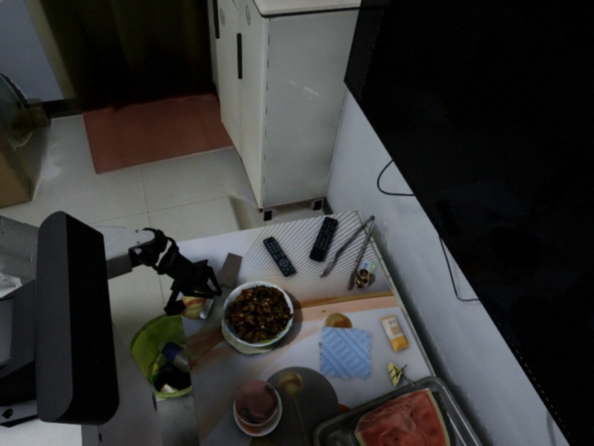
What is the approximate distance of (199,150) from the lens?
230.1 centimetres

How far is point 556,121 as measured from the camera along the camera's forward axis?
653mm

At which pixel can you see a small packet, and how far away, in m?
(396, 340), 1.156 m

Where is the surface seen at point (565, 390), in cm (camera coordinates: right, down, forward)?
(45.1, 28.1, 73.8)

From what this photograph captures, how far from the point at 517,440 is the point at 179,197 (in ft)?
5.395

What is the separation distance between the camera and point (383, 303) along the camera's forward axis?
123.6cm

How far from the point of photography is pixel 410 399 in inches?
39.27

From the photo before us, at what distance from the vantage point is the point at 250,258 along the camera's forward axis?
129.1 centimetres

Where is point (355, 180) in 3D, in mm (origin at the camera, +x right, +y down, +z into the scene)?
(226, -163, 1702)

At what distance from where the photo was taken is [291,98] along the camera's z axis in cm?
154.7

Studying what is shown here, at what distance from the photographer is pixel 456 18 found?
0.810 m

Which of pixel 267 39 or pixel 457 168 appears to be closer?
pixel 457 168

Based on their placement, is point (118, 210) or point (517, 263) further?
point (118, 210)

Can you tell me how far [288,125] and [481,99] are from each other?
93.5 centimetres

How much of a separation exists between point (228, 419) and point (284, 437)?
0.135 m

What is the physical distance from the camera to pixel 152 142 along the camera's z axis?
231.1 centimetres

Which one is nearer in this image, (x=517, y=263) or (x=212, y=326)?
(x=517, y=263)

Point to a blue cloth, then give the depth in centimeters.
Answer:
(346, 350), 114.2 centimeters

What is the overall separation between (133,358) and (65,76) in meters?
2.065
